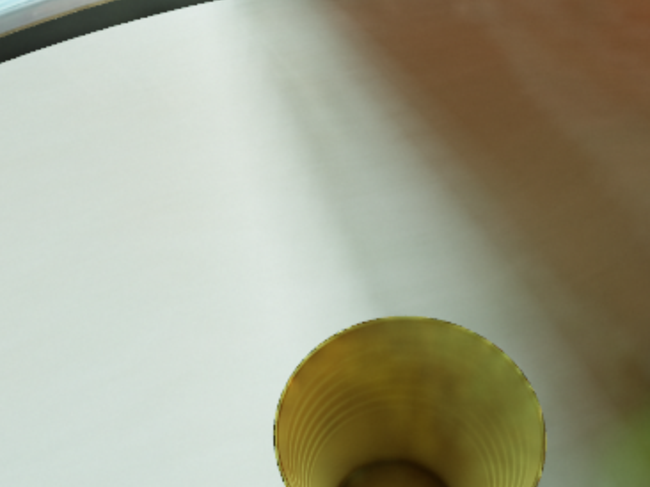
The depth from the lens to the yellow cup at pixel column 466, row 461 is 20.0 cm.
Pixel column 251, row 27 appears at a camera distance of 52.6 cm.
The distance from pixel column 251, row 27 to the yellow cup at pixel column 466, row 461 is 45.2 cm.
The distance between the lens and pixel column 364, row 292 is 29.6 cm.
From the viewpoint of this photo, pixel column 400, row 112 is 41.1 cm away.
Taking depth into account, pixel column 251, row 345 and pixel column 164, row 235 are 9.8 cm apart.
